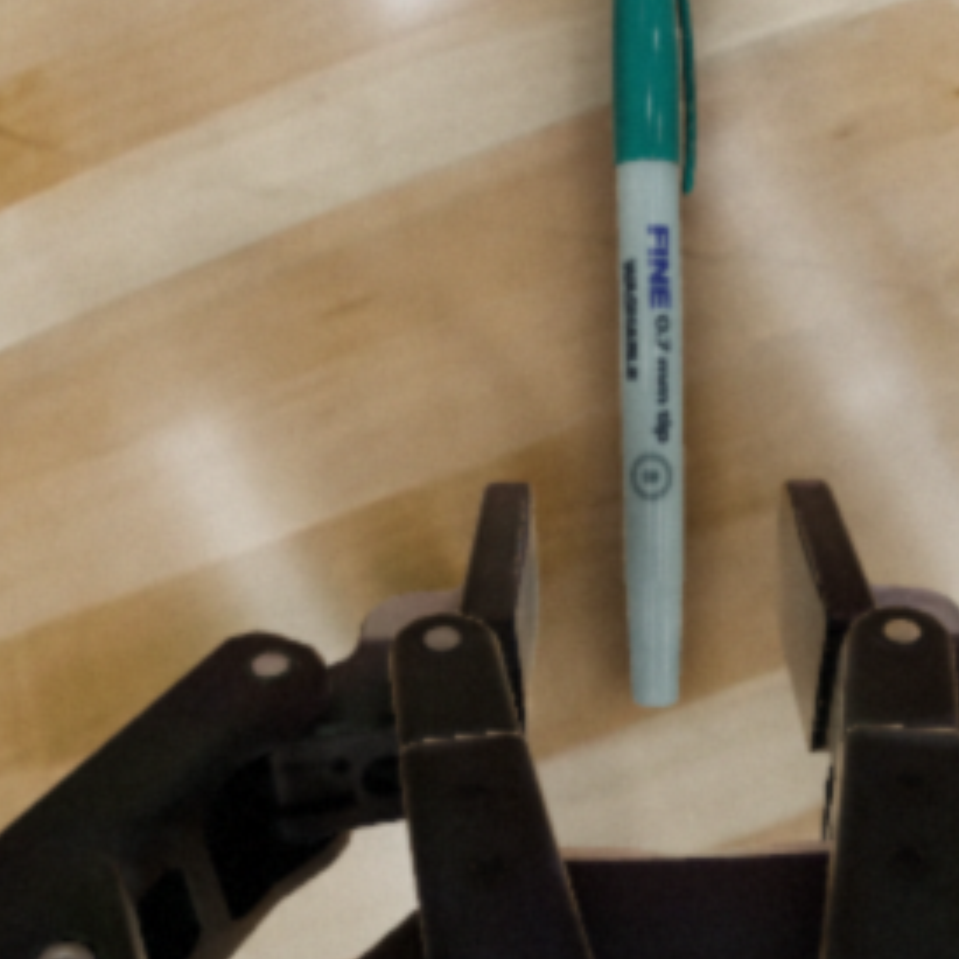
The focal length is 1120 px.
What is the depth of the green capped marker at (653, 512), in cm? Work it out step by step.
Actual size ≈ 9.1 cm
Endpoints: (647, 161), (657, 706)
Apparent size = √((657 − 647)² + (706 − 161)²) = 545 px
Depth = focal length × actual size ÷ apparent size = 1120 × 9.1 ÷ 545 = 18.7 cm
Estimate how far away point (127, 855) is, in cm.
8.5
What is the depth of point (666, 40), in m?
0.189
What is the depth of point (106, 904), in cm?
7.7
